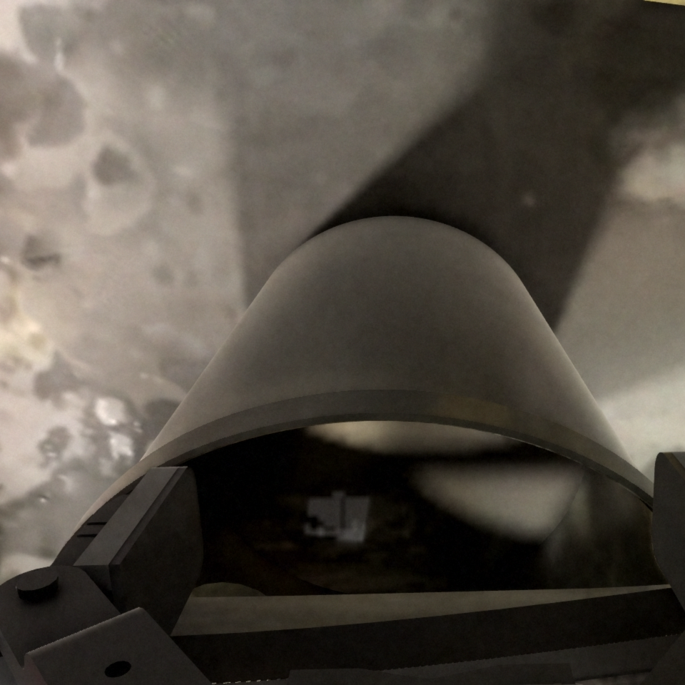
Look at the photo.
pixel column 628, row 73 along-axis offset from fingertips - 22cm
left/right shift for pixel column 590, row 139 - right by 8cm
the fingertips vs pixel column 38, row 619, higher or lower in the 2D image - higher
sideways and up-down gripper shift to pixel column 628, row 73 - right by 9cm; up by 9cm
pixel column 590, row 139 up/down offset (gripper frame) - up by 7cm
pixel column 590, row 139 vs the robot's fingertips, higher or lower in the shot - higher
